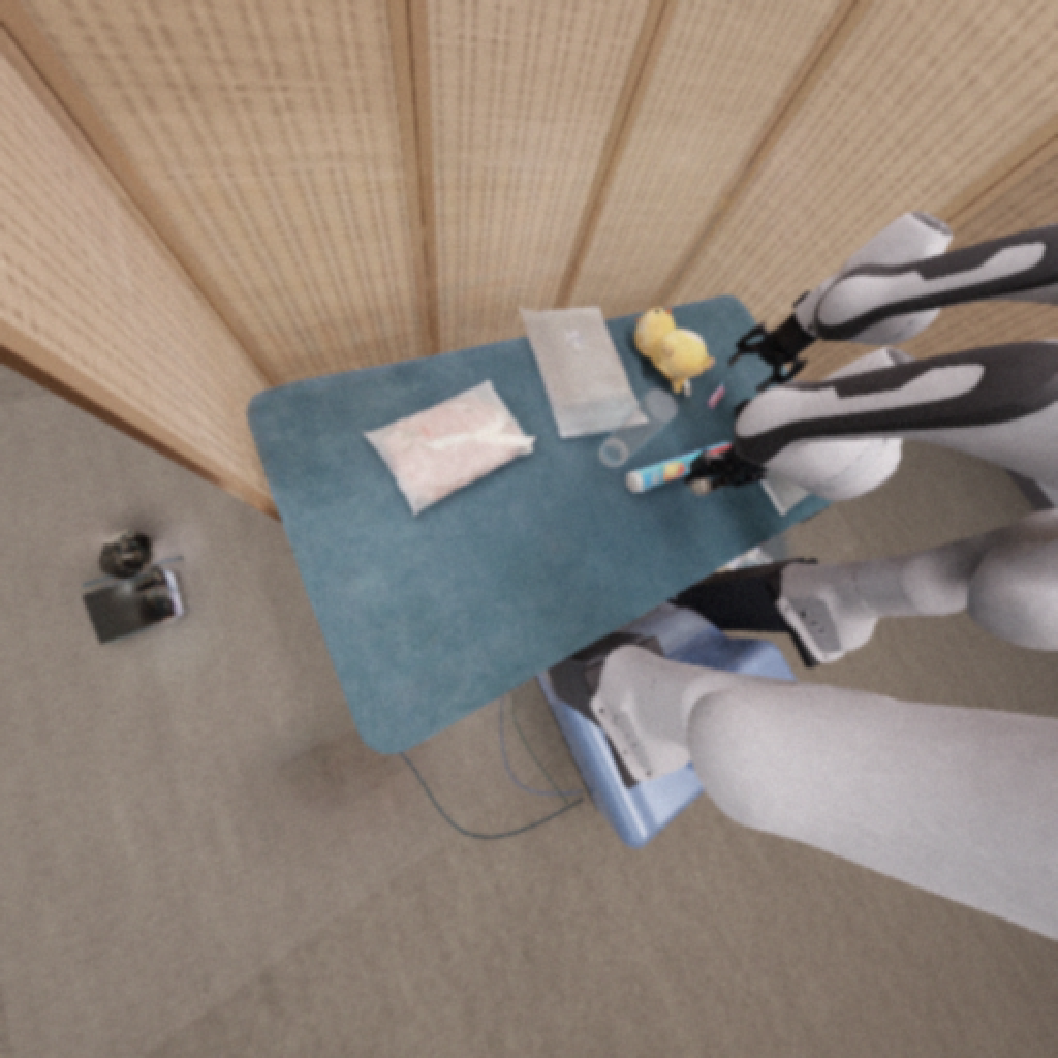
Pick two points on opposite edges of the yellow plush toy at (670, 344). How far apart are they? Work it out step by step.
Actual size ≈ 20.0 cm
Opposite edges: (644, 314), (697, 376)
Size in pixels = √((697 - 644)² + (376 - 314)²) = 82 px
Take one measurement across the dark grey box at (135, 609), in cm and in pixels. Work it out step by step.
Actual size ≈ 17.7 cm
Opposite edges: (126, 581), (143, 632)
Size in pixels = √((143 - 126)² + (632 - 581)²) = 54 px
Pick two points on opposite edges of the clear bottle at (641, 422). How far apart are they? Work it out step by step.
Actual size ≈ 19.6 cm
Opposite edges: (602, 462), (670, 394)
Size in pixels = √((670 - 602)² + (462 - 394)²) = 96 px
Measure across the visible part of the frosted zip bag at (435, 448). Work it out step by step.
Actual size ≈ 27.3 cm
Opposite edges: (392, 472), (507, 410)
Size in pixels = √((507 - 392)² + (472 - 410)²) = 131 px
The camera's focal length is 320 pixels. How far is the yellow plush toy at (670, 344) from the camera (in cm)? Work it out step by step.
Depth = focal length · actual size / size in pixels = 320 · 20.0 / 82 = 78.0 cm
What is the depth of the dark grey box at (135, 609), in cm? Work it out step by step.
Depth = focal length · actual size / size in pixels = 320 · 17.7 / 54 = 104.9 cm
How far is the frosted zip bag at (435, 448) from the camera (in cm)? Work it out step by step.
Depth = focal length · actual size / size in pixels = 320 · 27.3 / 131 = 66.7 cm
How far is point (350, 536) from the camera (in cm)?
57.0
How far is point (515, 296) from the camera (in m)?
1.05
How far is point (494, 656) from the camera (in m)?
0.57
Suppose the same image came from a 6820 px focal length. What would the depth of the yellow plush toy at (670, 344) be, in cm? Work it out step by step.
Depth = focal length · actual size / size in pixels = 6820 · 20.0 / 82 = 1663.4 cm
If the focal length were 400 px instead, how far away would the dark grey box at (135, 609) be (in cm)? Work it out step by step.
Depth = focal length · actual size / size in pixels = 400 · 17.7 / 54 = 131.1 cm
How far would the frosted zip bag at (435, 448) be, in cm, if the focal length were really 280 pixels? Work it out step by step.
Depth = focal length · actual size / size in pixels = 280 · 27.3 / 131 = 58.4 cm
